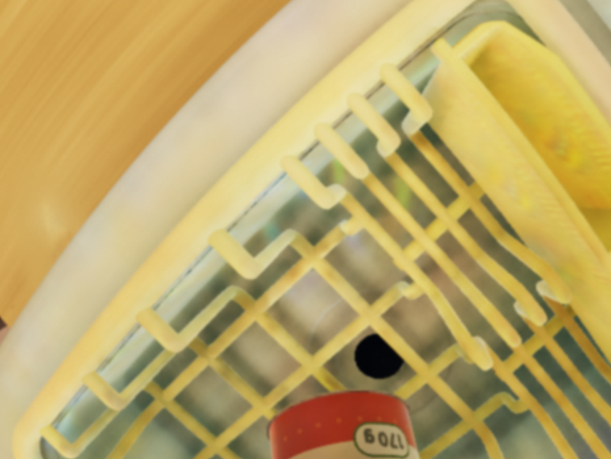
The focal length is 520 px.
Camera-to-yellow dish rack near (581, 238) range?
a: 9.7 cm
b: 14.8 cm
c: 6.3 cm
d: 4.1 cm

a

Which one is less deep in the scene, pixel (143, 450) or pixel (13, 396)?
a: pixel (143, 450)
b: pixel (13, 396)

b

What's the as-the-crow-flies distance from pixel (143, 450) to the yellow dish rack near (581, 238)?
a: 15.4 cm
b: 22.3 cm

a

Please report the distance between the lens and pixel (498, 413).
a: 16.7 cm
b: 32.1 cm
c: 4.5 cm
d: 8.7 cm

a

Distance, pixel (79, 332) to pixel (498, 413)?
a: 28.3 cm
b: 20.0 cm
c: 14.1 cm
d: 9.9 cm

c

Pixel (524, 213) is how far from the camera?
a: 75.1 cm
b: 11.8 cm
c: 40.5 cm
d: 21.8 cm

b

Who is nearer to the camera, pixel (179, 247) or pixel (401, 389)?
a: pixel (179, 247)
b: pixel (401, 389)

a

Work out how far pixel (79, 332) is from the camera's viewpoint.
a: 11.9 cm
b: 25.2 cm
c: 17.3 cm

a

